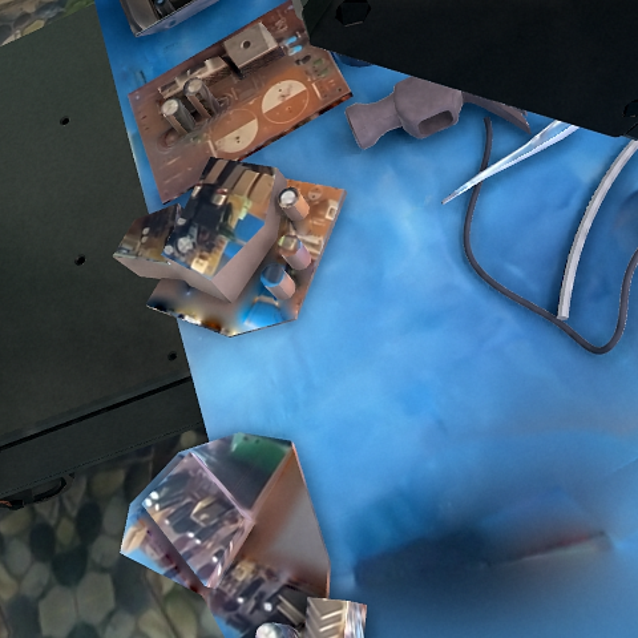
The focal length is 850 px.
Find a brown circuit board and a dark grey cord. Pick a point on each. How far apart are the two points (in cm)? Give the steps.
Brown circuit board: pixel (238, 287), depth ≈ 49.5 cm
Dark grey cord: pixel (465, 234), depth ≈ 46.9 cm
Gap in the image plane ≈ 13.2 cm
Depth gap = 49.5 - 46.9 = 2.6 cm
Total distance = √(gap in the image plane² + depth gap²) = √(13.2² + 2.6²) = 13.5 cm
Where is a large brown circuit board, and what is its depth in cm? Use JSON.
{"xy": [205, 110], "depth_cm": 55.2}
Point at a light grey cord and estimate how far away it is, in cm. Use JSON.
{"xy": [564, 314], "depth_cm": 43.1}
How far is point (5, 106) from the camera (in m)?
0.98
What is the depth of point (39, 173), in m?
0.93
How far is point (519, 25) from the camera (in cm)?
14.1
